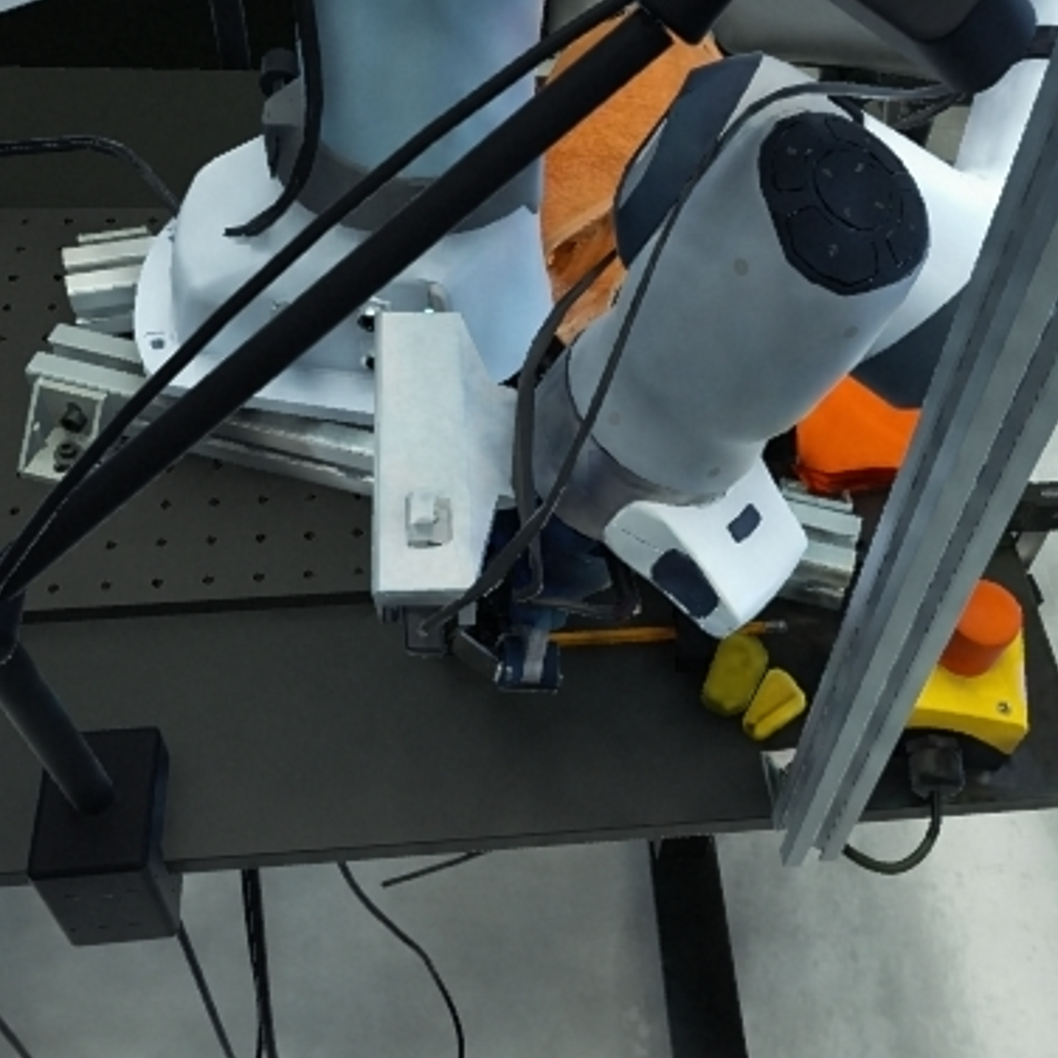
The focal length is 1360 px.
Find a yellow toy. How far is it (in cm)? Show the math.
Position in the image: (761, 716)
Endpoints: (760, 739), (791, 678)
Apparent size = sqrt((791 - 760)^2 + (739 - 678)^2) = 68 px
Real size: about 3.8 cm
Depth = focal length * real size / apparent size = 1360 * 3.8 / 68 = 76.0 cm
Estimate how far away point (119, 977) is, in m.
1.288
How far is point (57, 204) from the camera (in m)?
0.886
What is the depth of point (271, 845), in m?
0.639
